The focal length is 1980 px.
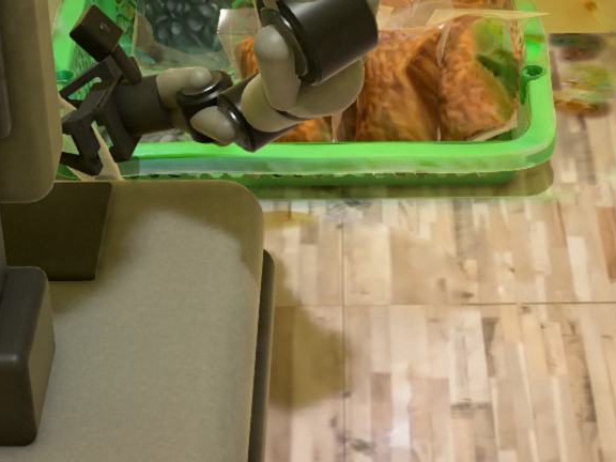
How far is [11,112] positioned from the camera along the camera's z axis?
1.534 meters

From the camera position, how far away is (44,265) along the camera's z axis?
1716mm

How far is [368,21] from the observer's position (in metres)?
1.570

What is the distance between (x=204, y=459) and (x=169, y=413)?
0.201 ft

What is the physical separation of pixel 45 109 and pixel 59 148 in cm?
6.8

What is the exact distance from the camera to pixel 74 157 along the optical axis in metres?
1.956

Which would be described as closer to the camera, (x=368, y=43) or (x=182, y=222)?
(x=368, y=43)

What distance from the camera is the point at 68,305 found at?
167.9cm

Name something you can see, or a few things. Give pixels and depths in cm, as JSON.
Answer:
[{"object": "brown packet", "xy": [490, 85], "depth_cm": 213.6}]

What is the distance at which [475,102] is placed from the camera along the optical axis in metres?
2.126

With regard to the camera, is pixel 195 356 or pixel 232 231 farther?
pixel 232 231

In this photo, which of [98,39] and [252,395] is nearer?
[252,395]

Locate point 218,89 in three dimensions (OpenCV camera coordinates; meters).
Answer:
(-0.085, -0.134, 1.879)

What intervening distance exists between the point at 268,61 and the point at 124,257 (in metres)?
0.260

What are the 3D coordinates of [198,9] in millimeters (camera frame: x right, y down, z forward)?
(-130, -263, 2351)

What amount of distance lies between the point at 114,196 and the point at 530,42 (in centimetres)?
60.9

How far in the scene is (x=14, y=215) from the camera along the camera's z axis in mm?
1782

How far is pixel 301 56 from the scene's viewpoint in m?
1.568
